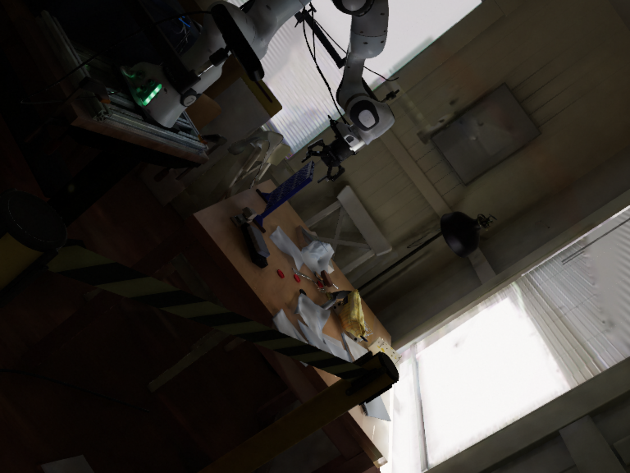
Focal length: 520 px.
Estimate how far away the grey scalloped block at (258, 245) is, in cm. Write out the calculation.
Actual span ≈ 11.1 cm
Edges: (250, 225), (264, 258)
Apparent span = √((264 − 250)² + (258 − 225)²) = 36 px
Depth = focal length × actual span / apparent span = 520 × 11.1 / 36 = 160.3 cm
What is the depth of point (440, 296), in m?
2.59
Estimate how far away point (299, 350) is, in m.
0.85
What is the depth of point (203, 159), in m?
1.81
